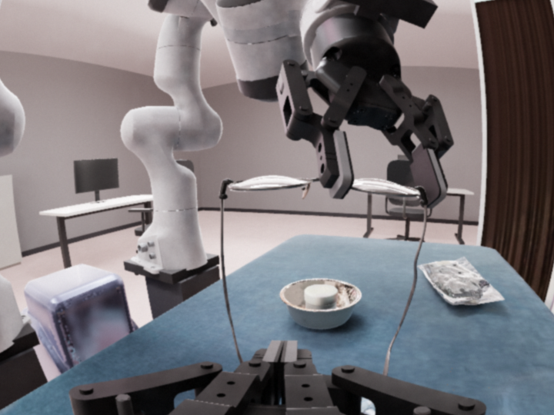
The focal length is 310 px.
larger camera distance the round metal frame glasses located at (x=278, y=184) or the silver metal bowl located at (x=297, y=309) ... The silver metal bowl
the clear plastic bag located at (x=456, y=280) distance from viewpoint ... 0.53 meters
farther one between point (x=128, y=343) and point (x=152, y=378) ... Point (x=128, y=343)
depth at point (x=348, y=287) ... 0.50 meters
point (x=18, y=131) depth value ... 0.35 meters
